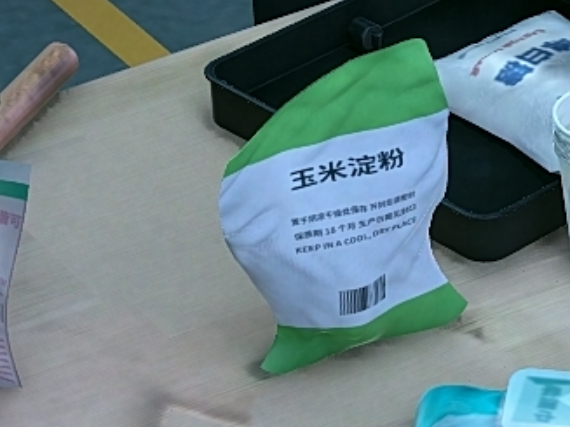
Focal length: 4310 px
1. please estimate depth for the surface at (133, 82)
287 cm.
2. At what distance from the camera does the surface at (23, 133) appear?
Its depth is about 282 cm.
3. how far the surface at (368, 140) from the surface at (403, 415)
Around 16 cm.
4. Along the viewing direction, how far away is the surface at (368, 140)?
Around 251 cm.
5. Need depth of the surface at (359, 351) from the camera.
Estimated at 258 cm.
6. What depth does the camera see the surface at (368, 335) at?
Looks like 257 cm.
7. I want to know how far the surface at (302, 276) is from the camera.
253 cm.
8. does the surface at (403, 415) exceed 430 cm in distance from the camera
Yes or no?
no
